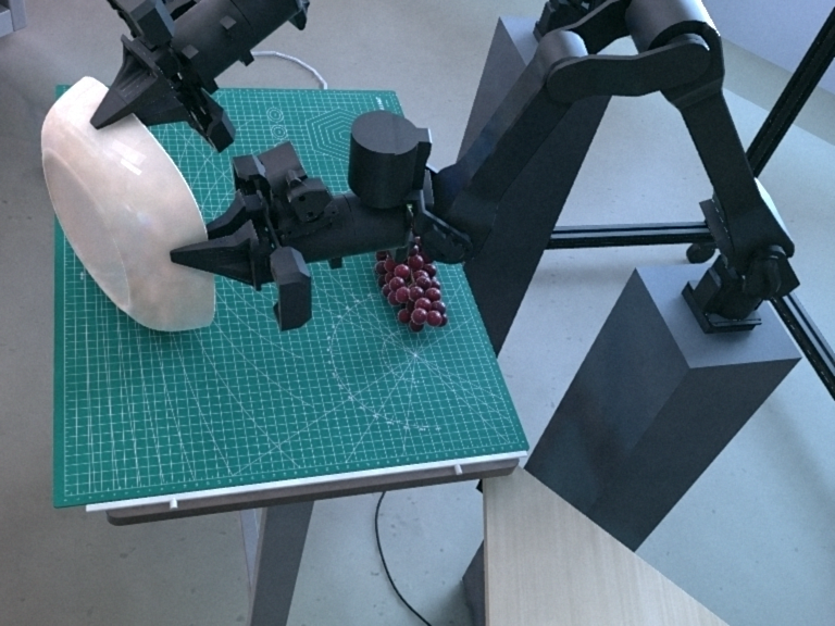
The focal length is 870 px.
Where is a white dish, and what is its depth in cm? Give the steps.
Position in the image: (139, 209)
Opposite edges: (54, 103), (204, 326)
Size in the image = sqrt((204 - 54)^2 + (326 - 103)^2) = 269 px
Real size: about 23.7 cm
Distance = focal length * real size / size in the image = 870 * 23.7 / 269 = 76.7 cm
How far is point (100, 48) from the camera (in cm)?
236.3
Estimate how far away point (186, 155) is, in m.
1.067
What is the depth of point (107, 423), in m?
0.807
